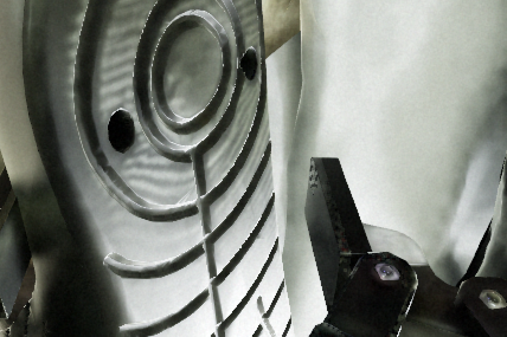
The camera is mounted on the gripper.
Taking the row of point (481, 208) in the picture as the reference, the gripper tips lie above it.
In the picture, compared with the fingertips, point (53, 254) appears lower.
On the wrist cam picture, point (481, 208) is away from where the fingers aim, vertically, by 10 cm down.
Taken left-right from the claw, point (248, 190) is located 2 cm right.
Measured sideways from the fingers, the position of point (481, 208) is 16 cm right.
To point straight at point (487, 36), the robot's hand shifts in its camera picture up.
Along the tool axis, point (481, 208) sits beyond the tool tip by 9 cm.
